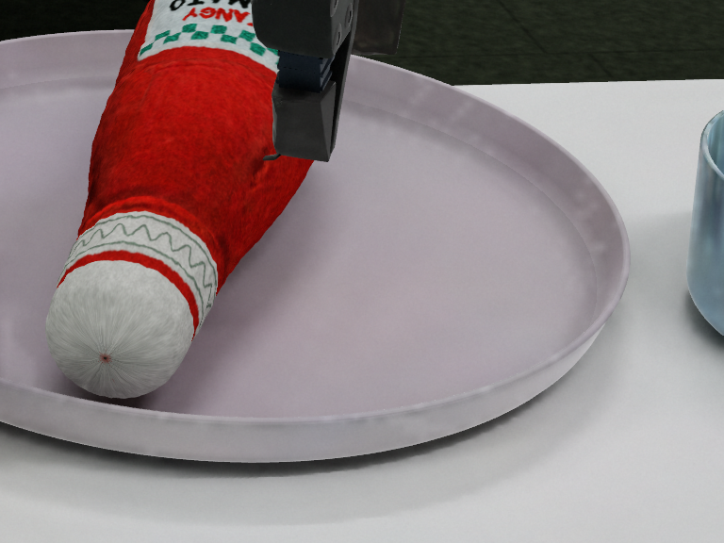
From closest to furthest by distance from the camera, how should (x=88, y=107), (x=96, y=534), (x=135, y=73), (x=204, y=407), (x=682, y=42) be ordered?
(x=96, y=534) < (x=204, y=407) < (x=135, y=73) < (x=88, y=107) < (x=682, y=42)

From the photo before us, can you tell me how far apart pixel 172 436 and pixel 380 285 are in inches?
5.22

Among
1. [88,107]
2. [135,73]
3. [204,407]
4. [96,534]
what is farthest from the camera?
[88,107]

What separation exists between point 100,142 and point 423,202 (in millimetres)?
134

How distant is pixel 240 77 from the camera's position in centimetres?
74.4

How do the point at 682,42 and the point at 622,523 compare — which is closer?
the point at 622,523

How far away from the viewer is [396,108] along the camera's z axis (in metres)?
0.88

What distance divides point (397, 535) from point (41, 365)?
12.3 centimetres

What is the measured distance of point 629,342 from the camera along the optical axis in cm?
76.1

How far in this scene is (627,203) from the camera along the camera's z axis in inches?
33.50

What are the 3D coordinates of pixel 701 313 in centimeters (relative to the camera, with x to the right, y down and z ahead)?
(11.0, 1.4, 77.2)

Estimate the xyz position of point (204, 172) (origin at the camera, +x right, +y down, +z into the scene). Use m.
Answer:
(-0.047, -0.029, 0.710)

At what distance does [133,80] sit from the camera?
749 millimetres

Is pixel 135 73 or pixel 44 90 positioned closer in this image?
pixel 135 73

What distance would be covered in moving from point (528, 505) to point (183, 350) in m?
0.11

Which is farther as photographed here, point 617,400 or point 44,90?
point 44,90

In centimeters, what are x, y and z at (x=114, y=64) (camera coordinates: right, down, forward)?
(-9.1, -7.6, 88.0)

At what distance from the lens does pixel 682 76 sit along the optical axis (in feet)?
8.12

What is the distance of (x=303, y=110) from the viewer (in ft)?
1.89

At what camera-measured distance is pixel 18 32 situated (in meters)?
2.39

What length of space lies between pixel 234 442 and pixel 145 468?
0.093 ft

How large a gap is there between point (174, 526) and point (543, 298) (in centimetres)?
17.8

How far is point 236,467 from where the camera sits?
67.3 centimetres
